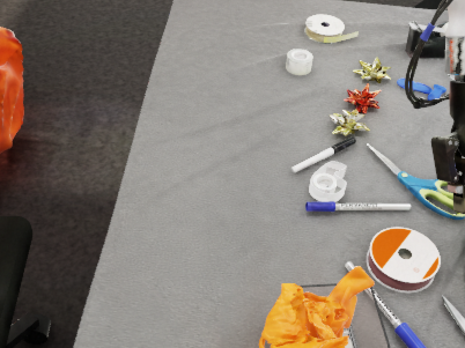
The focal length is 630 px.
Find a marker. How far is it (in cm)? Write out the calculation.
Location: (403, 207)
Edges: (335, 206), (410, 206)
Apparent span = 410 - 335 = 75 px
Physical span ~ 11.9 cm
Depth = focal length * physical span / apparent span = 630 * 11.9 / 75 = 100.0 cm
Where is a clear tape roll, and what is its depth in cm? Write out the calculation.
Location: (325, 189)
Edges: (310, 179), (345, 182)
Apparent span = sqrt((345 - 310)**2 + (182 - 179)**2) = 35 px
Physical span ~ 5.6 cm
Depth = focal length * physical span / apparent span = 630 * 5.6 / 35 = 100.8 cm
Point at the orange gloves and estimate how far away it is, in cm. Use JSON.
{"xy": [300, 335], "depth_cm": 71.0}
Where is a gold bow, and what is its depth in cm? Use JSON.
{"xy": [347, 123], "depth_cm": 111.4}
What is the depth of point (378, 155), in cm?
106.3
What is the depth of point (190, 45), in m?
1.27
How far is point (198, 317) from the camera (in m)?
0.82
